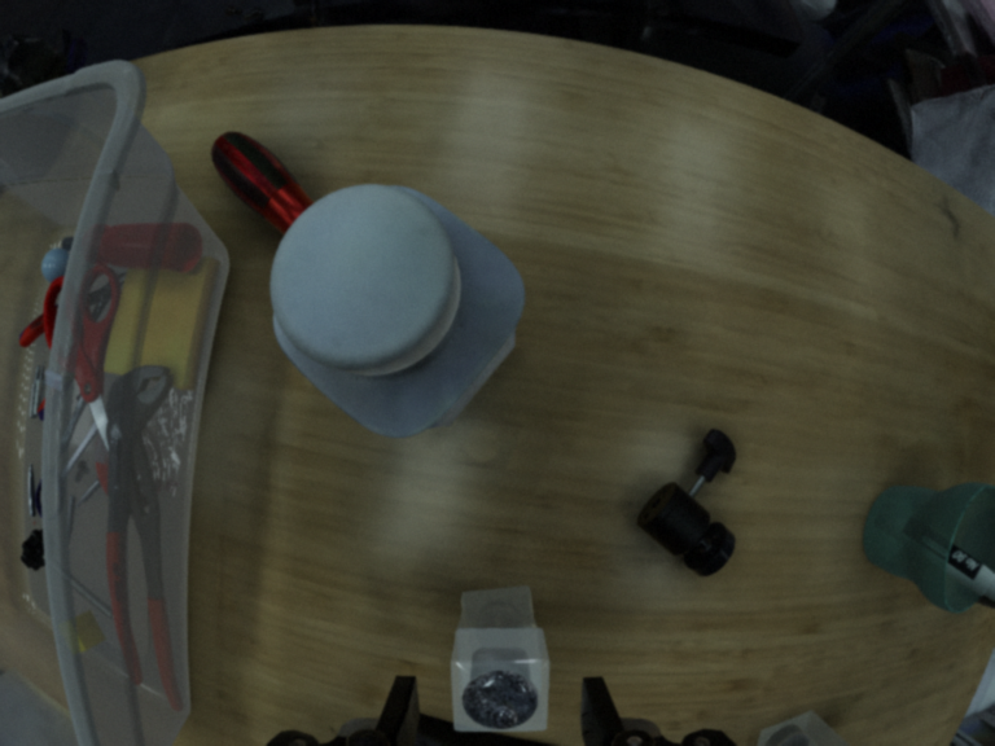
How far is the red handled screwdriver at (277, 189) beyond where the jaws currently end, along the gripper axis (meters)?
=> Around 0.052m
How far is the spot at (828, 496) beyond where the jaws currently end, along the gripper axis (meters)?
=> Around 0.082m
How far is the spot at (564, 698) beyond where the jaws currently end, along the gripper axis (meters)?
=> Around 0.083m
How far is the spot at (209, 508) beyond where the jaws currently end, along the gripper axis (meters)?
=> Around 0.082m
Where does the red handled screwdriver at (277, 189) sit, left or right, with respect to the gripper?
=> Left
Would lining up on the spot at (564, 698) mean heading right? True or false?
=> True
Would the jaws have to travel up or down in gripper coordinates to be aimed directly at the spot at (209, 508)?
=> Up
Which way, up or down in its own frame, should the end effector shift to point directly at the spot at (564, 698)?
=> Down
